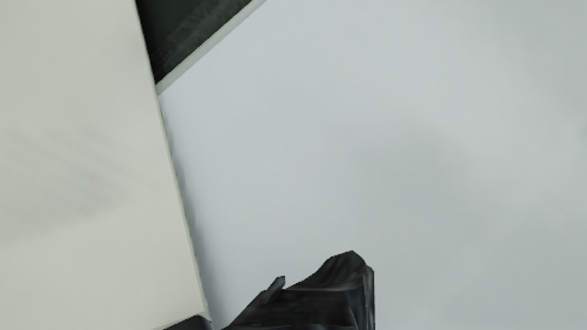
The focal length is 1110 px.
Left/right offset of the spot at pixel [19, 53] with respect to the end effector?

Left 10.5cm

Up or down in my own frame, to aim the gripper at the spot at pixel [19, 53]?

Down

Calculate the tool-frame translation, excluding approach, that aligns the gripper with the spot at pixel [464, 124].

Left 0.2cm and down 3.5cm

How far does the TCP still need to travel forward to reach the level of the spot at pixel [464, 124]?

9.8cm

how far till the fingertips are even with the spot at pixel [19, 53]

11.7cm

